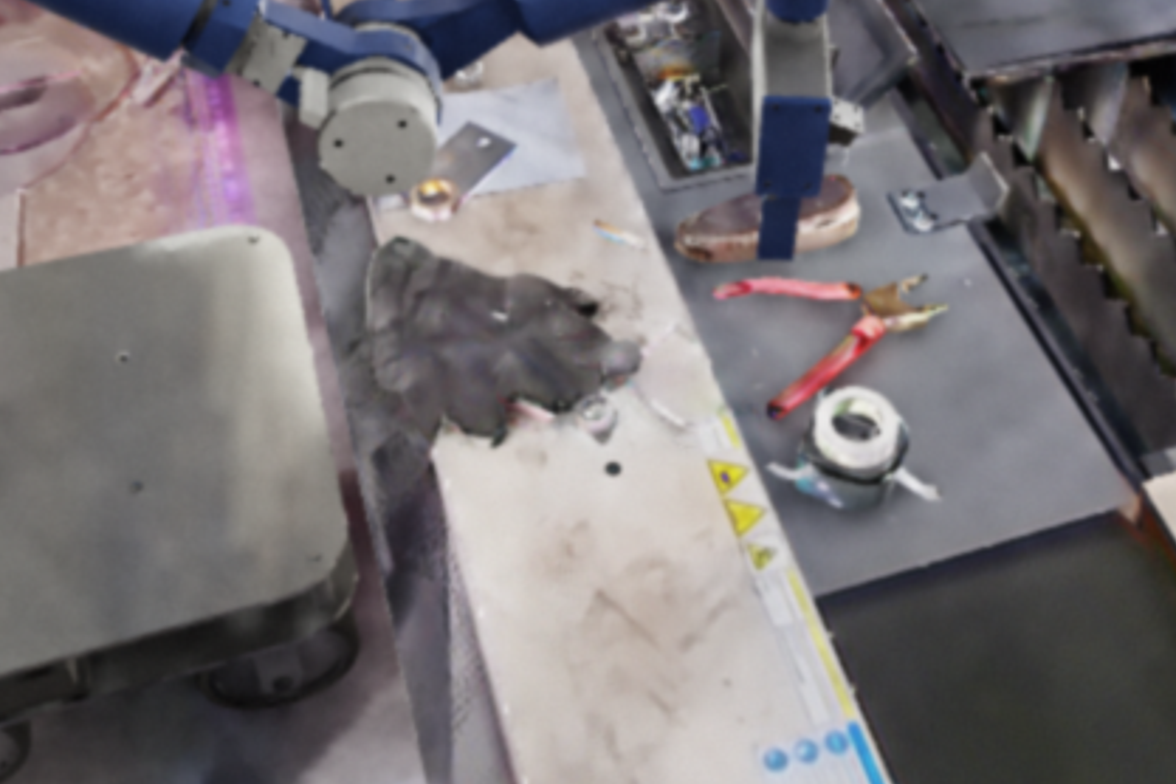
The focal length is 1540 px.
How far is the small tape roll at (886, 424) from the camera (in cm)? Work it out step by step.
Real span ≈ 5.8 cm
Edges: (815, 427), (899, 427)
Apparent span = 899 - 815 = 84 px
Distance = focal length * real span / apparent span = 1540 * 5.8 / 84 = 106.3 cm
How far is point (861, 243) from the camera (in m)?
1.250
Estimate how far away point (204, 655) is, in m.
1.516
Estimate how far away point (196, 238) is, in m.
1.797
